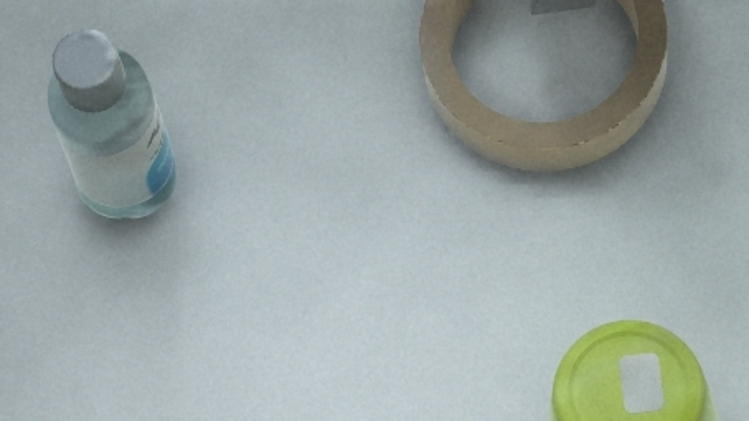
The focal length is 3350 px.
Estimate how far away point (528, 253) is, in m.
1.33
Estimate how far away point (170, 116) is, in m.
1.35
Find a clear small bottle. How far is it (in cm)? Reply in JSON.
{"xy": [109, 167], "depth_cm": 128.5}
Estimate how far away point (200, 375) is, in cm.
132.1
